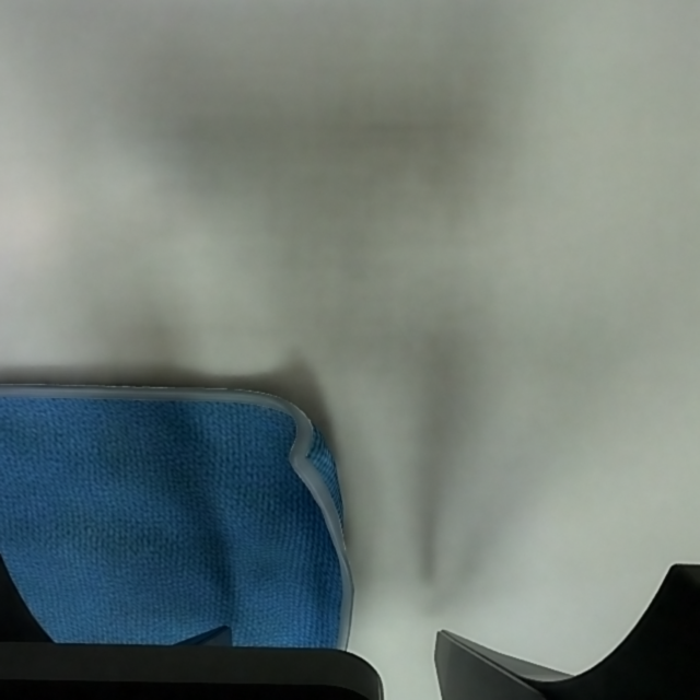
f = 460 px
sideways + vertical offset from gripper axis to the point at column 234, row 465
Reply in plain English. To center the point at column 234, row 465 on the tool axis, the gripper moves 0.03 m left and 0.06 m up.
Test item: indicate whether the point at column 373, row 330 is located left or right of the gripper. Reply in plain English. Right!
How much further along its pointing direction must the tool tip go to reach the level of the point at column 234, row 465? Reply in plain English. 0.01 m.
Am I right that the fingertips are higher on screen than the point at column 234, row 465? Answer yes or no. No.
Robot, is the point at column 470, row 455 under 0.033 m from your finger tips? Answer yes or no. no
